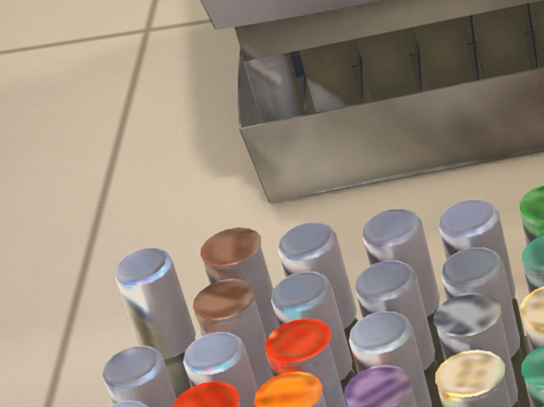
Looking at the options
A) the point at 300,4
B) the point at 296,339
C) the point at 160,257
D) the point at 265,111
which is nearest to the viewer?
the point at 296,339

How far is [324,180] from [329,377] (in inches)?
7.55

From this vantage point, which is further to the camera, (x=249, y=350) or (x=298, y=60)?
(x=298, y=60)

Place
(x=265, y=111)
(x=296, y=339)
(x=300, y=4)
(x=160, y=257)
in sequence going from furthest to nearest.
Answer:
(x=265, y=111) → (x=300, y=4) → (x=160, y=257) → (x=296, y=339)

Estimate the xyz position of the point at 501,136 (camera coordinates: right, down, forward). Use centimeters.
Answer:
(7.2, -2.1, 70.6)

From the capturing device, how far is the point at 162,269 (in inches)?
22.21

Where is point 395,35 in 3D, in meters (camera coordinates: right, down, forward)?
(0.038, -0.051, 0.692)

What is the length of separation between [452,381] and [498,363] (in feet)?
0.04

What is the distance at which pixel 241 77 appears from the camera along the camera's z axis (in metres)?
0.73

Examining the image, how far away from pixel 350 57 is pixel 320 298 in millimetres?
193

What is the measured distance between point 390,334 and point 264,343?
43 mm

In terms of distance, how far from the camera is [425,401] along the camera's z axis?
53.3cm

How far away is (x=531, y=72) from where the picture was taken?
68.9cm

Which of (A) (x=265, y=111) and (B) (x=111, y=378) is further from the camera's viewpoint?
(A) (x=265, y=111)

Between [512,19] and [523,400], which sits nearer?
[523,400]

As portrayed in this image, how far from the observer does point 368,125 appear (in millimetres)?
701

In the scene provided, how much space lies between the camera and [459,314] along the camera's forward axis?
52.1 centimetres

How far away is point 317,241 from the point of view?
559 millimetres

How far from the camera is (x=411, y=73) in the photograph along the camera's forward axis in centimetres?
70.4

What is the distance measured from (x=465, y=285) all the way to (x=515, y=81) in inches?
6.72

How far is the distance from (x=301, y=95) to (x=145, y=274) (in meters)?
0.17

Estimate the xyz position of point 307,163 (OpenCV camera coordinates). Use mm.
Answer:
(11, -12, 710)

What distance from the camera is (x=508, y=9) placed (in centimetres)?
68.7
